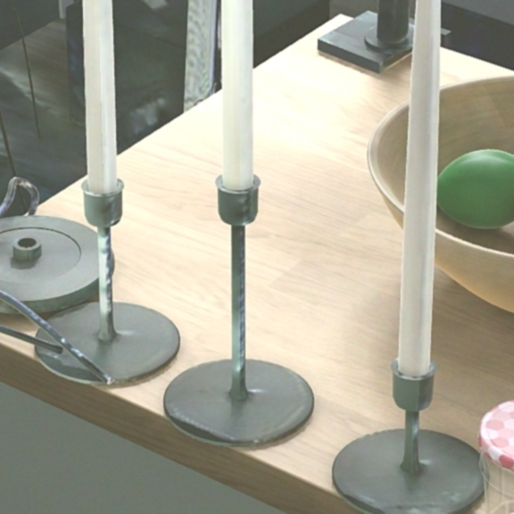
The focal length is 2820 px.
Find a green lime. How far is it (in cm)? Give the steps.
Location: (493, 195)
Edge pixels: (460, 222), (510, 153)
Size in pixels = sqrt((510 - 460)^2 + (222 - 153)^2) = 85 px
Real size: about 7.0 cm
Depth = focal length * real size / size in pixels = 2820 * 7.0 / 85 = 232.2 cm
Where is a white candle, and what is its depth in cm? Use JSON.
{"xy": [232, 164], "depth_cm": 208.2}
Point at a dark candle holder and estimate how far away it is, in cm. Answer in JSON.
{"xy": [265, 403], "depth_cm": 219.2}
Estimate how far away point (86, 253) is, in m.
2.36
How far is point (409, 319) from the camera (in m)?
2.03
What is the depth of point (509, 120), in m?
2.42
